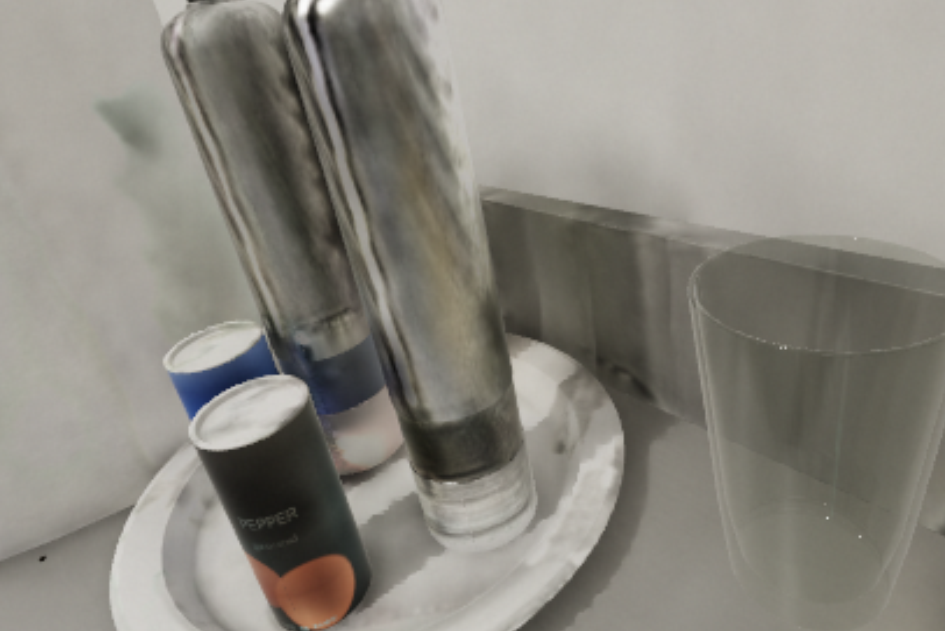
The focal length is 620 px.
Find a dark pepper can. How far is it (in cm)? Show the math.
Pixel: (296, 541)
Edges: (236, 386), (344, 617)
Apparent size = √((344 − 236)² + (617 − 386)²) = 255 px
Real size ≈ 9.6 cm
Distance from the camera = focal length × real size ÷ apparent size = 620 × 9.6 ÷ 255 = 23.3 cm
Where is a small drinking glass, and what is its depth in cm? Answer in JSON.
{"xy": [834, 434], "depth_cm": 16.0}
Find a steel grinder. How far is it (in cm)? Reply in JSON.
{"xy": [366, 82], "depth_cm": 17.6}
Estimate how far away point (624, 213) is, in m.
0.305
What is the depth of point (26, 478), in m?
0.289
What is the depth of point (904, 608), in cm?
20.7
